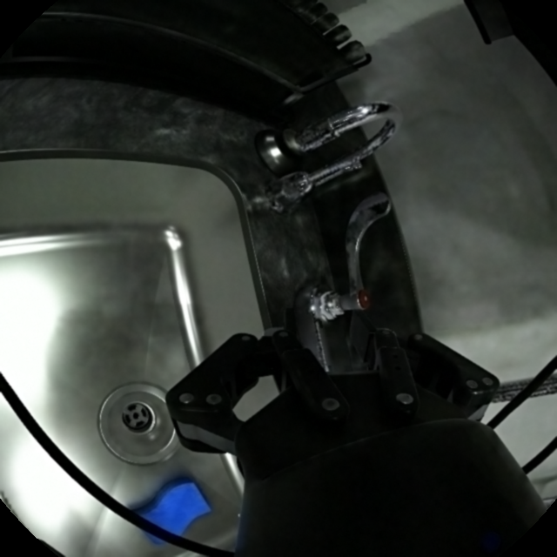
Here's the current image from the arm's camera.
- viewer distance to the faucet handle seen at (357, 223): 9.2 inches
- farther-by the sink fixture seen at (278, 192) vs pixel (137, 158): 3.1 inches
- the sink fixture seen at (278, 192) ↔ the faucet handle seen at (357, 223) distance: 3.5 inches
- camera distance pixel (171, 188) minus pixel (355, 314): 3.1 inches
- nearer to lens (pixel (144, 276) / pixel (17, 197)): pixel (17, 197)
